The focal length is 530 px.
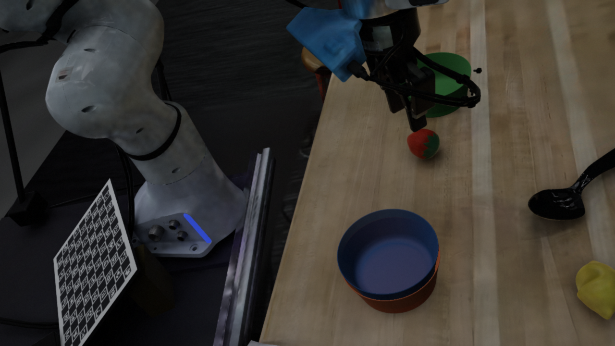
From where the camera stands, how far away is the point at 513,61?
2.892 ft

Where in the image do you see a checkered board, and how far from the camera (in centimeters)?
(94, 285), 85.2 centimeters

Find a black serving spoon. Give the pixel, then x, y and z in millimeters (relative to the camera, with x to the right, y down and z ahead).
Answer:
(565, 198), at (322, 32, 661)

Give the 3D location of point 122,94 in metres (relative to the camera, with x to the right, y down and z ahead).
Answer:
(-0.227, -0.097, 0.651)

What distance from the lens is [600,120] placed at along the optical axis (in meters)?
0.739

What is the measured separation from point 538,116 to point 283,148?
1.748m

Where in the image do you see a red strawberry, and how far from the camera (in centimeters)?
[424, 146], 75.8 centimeters

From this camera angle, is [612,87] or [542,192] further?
[612,87]

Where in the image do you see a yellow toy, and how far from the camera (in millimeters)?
[592,275], 553 millimeters

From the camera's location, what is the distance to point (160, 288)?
2.746 feet

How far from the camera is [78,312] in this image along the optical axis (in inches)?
33.49

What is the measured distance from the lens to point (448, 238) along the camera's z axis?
0.681 m

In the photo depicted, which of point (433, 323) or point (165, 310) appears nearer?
point (433, 323)

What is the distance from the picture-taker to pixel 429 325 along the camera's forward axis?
0.608m

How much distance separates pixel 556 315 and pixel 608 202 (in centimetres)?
17.1

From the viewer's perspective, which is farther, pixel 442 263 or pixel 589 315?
pixel 442 263

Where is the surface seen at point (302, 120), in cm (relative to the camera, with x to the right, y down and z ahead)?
(-2.2, -25.5, 256.6)

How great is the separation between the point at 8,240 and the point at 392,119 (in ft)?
2.801

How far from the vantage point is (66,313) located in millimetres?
881

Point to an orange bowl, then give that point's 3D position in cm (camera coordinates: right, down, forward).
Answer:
(422, 296), at (13.2, 14.2, 60.9)

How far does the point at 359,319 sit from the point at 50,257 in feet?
2.314

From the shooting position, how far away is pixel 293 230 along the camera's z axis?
0.773m
